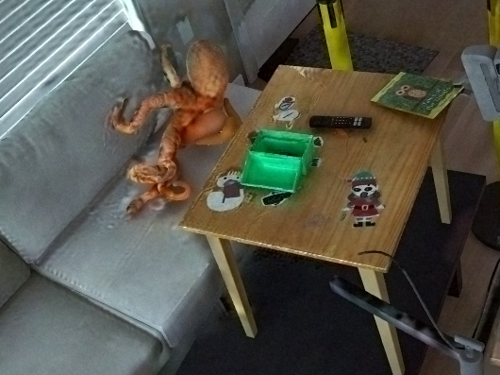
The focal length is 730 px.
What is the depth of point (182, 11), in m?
3.100
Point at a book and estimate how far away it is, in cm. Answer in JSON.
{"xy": [398, 97], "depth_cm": 180.3}
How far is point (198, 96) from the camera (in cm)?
258.5
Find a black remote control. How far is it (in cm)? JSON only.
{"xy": [325, 122], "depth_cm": 180.2}
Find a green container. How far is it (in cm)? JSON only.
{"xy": [266, 175], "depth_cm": 171.4}
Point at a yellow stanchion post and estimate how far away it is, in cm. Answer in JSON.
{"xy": [339, 43], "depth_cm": 221.9}
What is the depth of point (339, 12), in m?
2.155
